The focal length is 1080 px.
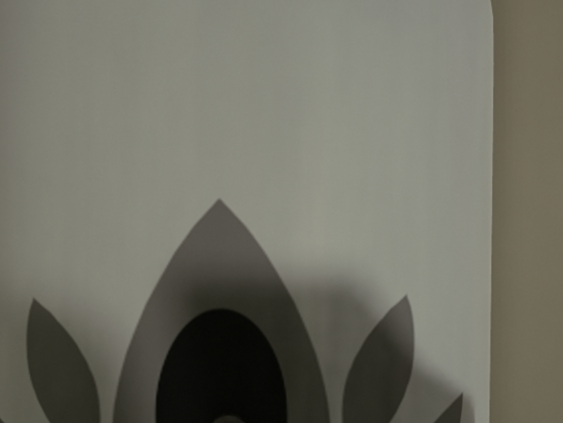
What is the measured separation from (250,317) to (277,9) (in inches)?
1.35

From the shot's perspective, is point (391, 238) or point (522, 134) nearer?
point (391, 238)

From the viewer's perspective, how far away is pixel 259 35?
120mm

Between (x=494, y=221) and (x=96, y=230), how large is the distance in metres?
0.079

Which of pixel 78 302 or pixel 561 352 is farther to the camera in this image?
pixel 561 352

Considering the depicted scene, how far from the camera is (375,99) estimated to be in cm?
12.3

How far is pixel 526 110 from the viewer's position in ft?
0.571

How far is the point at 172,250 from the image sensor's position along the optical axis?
120mm

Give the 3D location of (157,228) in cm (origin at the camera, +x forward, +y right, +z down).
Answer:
(12.0, -1.4, 0.2)

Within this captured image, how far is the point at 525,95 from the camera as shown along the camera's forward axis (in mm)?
174

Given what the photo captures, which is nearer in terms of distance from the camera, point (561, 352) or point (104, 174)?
point (104, 174)

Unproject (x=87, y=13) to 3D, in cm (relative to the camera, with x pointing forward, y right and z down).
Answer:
(12.1, -2.2, -2.2)

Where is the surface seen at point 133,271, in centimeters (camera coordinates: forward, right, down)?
(12.1, -1.7, 0.7)

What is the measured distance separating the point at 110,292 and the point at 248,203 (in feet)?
0.061

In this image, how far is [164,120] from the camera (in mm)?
120

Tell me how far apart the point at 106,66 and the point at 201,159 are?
0.58 inches

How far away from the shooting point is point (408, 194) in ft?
0.413

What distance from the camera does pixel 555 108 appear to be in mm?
174

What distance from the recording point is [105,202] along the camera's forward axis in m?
0.121
